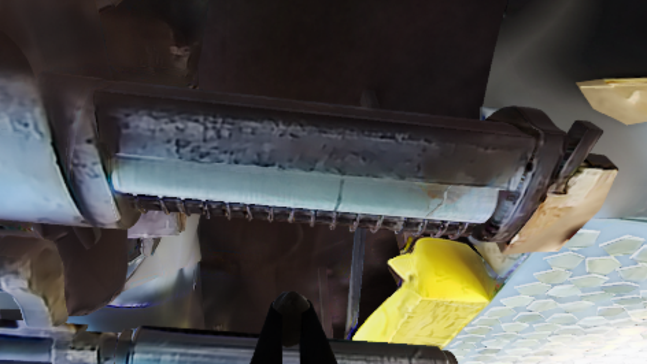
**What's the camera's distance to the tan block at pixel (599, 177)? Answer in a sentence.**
The range from the camera to the tan block at pixel (599, 177) is 242 mm.

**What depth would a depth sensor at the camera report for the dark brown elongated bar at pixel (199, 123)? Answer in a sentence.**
The z-distance from the camera to the dark brown elongated bar at pixel (199, 123) is 204 mm.

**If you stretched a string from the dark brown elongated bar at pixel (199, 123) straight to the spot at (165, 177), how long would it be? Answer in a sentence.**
The vector from the dark brown elongated bar at pixel (199, 123) to the spot at (165, 177) has a length of 41 mm.

